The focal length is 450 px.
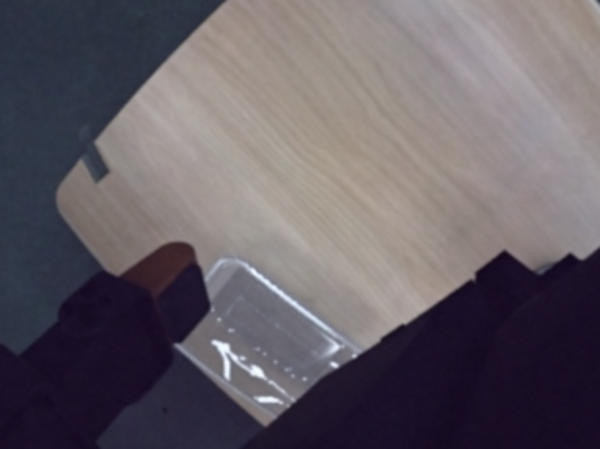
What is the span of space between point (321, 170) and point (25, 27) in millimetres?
1140

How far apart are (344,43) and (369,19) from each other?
0.113 feet

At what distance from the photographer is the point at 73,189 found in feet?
1.52

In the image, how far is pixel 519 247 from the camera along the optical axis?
16.74 inches

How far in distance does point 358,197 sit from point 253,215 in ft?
0.34

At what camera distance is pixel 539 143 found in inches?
15.89

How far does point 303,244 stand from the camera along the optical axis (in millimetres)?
447

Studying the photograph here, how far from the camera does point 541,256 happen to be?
0.42 meters

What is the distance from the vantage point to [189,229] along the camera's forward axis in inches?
17.97

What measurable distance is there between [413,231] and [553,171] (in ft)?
0.52

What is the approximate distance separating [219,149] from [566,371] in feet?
1.43

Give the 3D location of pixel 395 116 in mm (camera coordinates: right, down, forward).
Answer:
(90, -102, 414)

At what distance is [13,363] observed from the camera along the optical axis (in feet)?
0.32

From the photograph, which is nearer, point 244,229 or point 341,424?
point 341,424

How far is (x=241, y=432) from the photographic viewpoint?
2.424 ft

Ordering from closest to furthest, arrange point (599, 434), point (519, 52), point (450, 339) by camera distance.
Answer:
point (599, 434)
point (450, 339)
point (519, 52)

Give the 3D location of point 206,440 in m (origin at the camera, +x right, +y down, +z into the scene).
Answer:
(-0.173, 0.394, 0.751)

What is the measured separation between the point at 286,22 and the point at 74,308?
0.37 m

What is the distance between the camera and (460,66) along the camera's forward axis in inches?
15.68

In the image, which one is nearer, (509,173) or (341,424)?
(341,424)

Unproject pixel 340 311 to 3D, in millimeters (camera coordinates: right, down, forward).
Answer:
(40, 90, 456)

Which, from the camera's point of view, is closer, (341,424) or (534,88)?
(341,424)

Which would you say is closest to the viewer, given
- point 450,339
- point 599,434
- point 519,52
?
point 599,434
